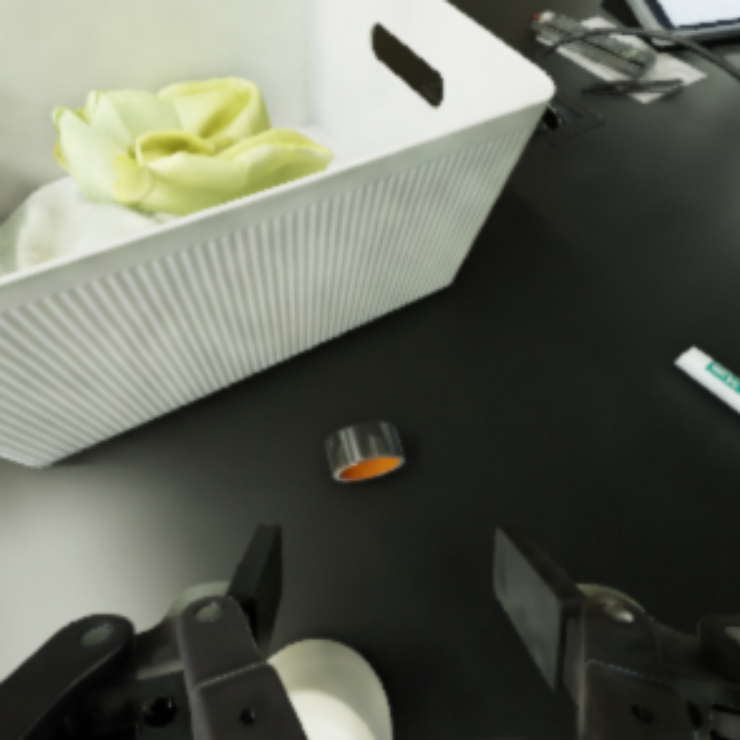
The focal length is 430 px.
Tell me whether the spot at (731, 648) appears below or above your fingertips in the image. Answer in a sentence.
The spot at (731, 648) appears below the fingertips in the image.
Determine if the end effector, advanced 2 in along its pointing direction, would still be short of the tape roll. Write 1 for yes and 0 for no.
1
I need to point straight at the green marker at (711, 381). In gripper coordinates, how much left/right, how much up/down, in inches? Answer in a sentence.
Go 10.4 in right and 1.1 in up.
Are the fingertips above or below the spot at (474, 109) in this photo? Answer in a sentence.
The fingertips appear below the spot at (474, 109) in the photo.
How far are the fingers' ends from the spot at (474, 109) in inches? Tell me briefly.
Approximately 11.5 in.
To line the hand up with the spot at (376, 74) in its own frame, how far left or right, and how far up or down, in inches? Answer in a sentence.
Move 0.5 in right and 11.1 in up.
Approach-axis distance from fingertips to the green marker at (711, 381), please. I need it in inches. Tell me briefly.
7.7 in from the fingertips.
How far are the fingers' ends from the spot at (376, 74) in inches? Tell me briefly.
approx 15.2 in
